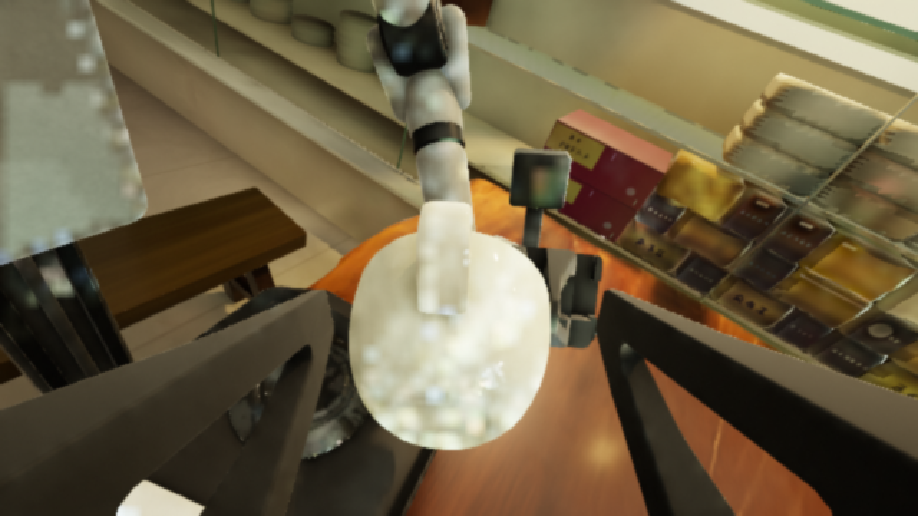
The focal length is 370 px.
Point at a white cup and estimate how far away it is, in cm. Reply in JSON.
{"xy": [442, 331], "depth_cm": 13.8}
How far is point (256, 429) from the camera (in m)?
0.077
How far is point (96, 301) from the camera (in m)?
0.485
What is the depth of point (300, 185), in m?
1.729
